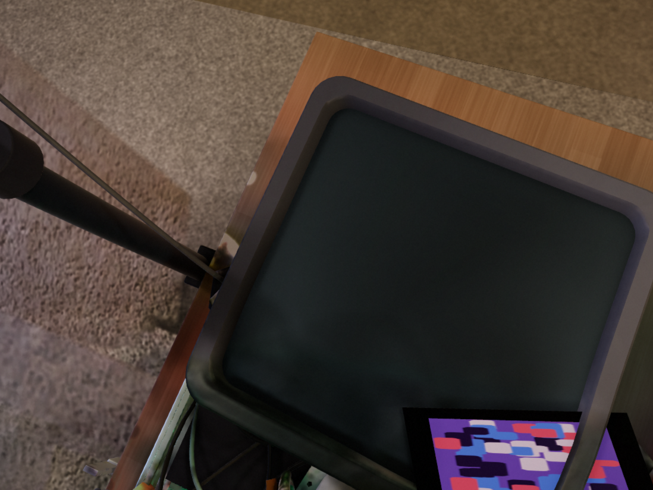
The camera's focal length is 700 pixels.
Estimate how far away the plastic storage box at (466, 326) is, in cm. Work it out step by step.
Actual size ≈ 34.6 cm
Opposite edges: (241, 241), (619, 384)
Size in pixels = √((619 - 241)² + (384 - 241)²) = 404 px
Depth = focal length × actual size / size in pixels = 700 × 34.6 / 404 = 60.0 cm
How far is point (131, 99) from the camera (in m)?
1.766
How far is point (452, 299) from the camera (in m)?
0.620
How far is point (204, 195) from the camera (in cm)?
168.0
